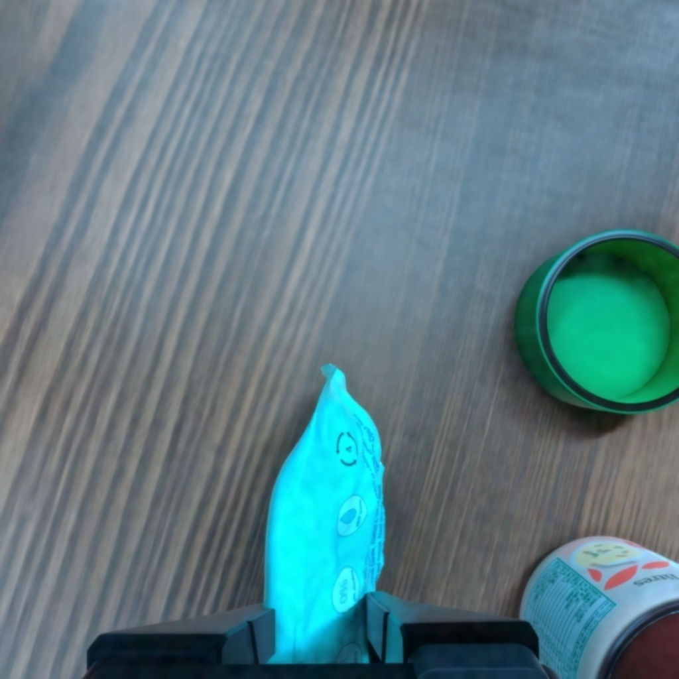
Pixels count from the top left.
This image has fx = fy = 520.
[request] The wet wipes pack at <333, 495> further away than point <250, 329>?
[reply] No.
[request] Is point <404, 193> set back farther from the camera than point <623, 646>?
[reply] Yes.
[request] Camera distance of point <541, 511>?
[reply] 20.8 centimeters.
